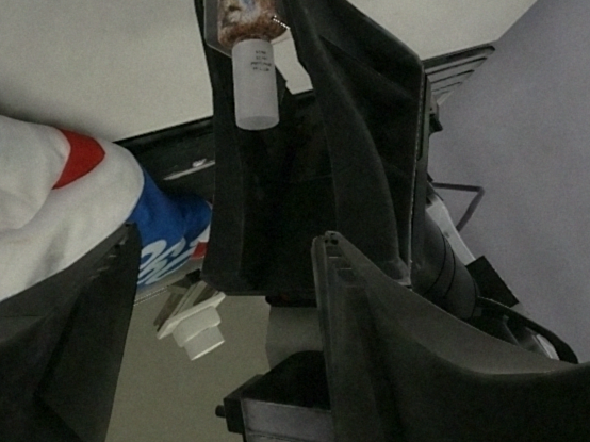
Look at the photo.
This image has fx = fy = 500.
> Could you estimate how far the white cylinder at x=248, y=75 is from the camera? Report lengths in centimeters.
18.2 centimeters
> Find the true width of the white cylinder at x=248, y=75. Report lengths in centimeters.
1.5 centimeters
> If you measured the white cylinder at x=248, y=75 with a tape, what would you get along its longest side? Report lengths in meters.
0.033 meters
